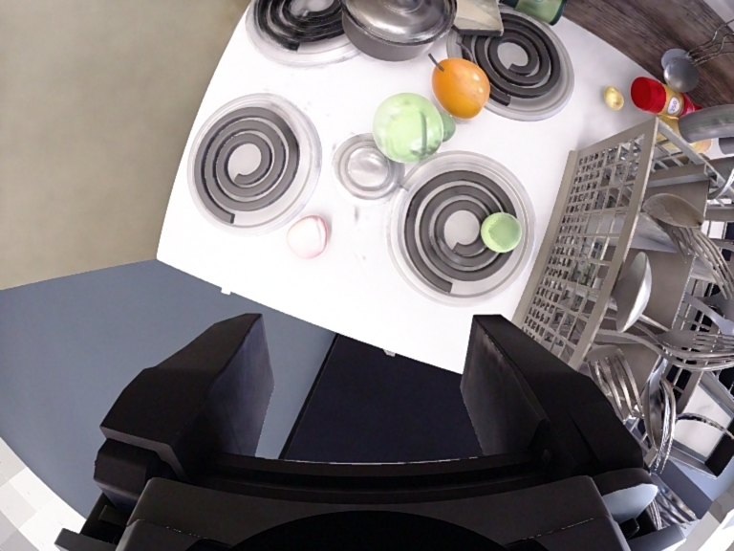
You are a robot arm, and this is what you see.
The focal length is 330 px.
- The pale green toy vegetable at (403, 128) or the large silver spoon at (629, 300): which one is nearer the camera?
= large silver spoon
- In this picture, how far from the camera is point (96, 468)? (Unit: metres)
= 0.033
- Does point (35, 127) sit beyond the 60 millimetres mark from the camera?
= Yes
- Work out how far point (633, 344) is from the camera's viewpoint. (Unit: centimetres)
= 18.3
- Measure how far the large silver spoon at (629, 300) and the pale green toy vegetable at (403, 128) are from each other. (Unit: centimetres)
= 17.4
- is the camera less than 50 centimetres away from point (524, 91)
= Yes
